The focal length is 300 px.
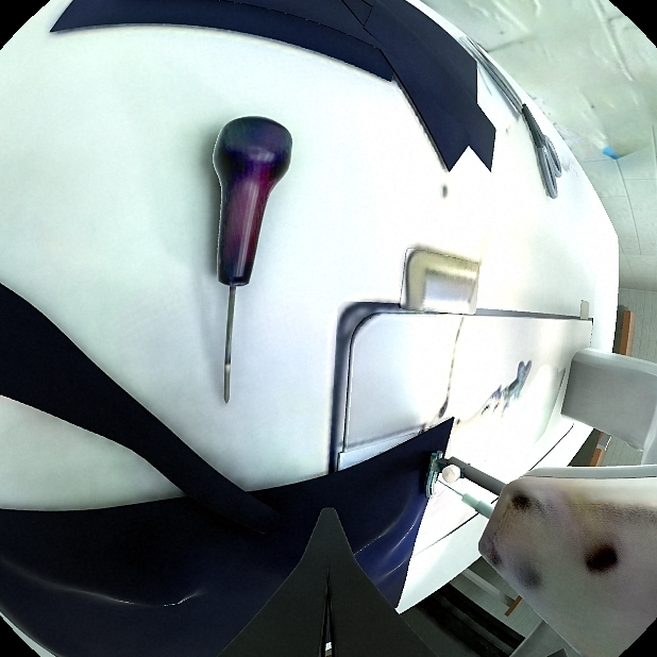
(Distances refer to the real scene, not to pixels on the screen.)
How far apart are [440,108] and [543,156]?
150 mm

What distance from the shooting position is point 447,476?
127 mm

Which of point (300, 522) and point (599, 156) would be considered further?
point (599, 156)

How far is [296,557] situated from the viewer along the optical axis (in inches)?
3.98

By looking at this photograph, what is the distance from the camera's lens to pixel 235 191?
0.07 m

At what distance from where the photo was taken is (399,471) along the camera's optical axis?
0.14 metres

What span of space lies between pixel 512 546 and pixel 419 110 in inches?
8.00

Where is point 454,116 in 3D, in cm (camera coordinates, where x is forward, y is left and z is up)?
(13.2, -7.2, 12.3)

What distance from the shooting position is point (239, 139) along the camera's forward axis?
66 mm

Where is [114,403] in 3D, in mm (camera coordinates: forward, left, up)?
(75, 67, -23)

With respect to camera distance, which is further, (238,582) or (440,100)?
(440,100)

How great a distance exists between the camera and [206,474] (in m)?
0.09

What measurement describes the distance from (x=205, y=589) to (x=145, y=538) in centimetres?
4.2

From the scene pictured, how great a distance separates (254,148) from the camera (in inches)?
2.66

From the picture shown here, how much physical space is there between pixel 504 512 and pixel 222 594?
5.25 inches

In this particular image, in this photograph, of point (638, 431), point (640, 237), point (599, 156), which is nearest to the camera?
point (638, 431)

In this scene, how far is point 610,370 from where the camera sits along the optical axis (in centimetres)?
23.7
